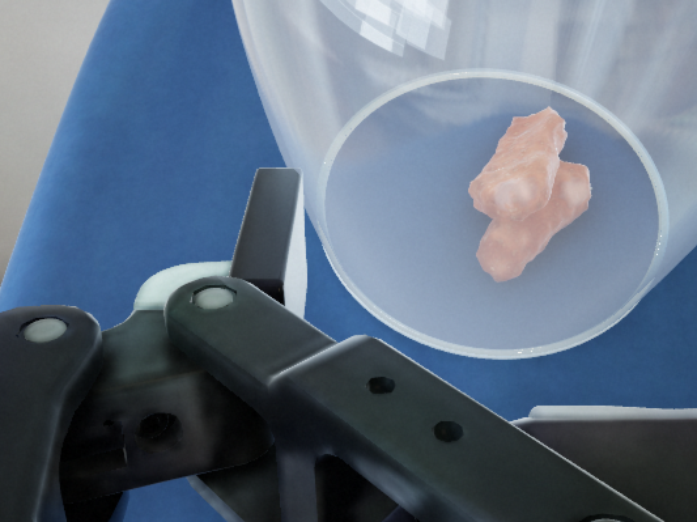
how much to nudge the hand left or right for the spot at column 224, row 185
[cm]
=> Just about 6.3 cm left.
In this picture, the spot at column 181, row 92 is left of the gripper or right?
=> I'd say left.
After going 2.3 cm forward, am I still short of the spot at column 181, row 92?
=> yes
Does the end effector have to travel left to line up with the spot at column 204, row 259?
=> yes
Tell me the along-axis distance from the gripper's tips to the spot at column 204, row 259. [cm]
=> Approx. 1.2 cm.
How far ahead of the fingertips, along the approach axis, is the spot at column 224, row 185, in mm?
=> About 28 mm, forward only.
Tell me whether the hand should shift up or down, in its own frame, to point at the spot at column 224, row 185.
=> It's down.
